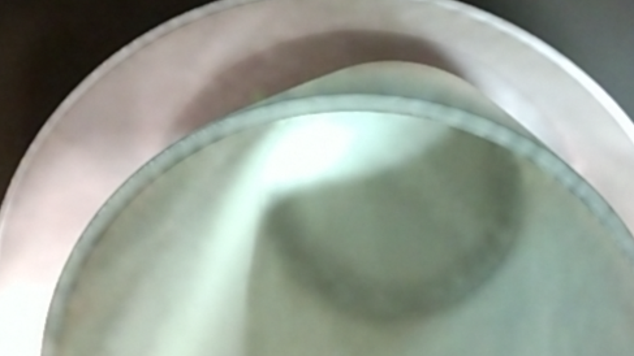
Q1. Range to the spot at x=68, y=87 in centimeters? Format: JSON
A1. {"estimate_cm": 19.1}

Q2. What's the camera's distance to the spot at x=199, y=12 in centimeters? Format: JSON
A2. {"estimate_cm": 13.4}

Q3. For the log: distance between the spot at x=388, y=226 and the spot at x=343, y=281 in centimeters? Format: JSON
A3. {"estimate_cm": 1.6}

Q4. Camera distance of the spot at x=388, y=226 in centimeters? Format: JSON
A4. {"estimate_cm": 18.4}

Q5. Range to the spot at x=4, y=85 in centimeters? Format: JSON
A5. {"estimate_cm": 19.3}

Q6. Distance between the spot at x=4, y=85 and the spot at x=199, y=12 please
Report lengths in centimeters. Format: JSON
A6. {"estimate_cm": 7.6}

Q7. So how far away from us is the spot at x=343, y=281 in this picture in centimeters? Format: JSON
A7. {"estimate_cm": 18.8}

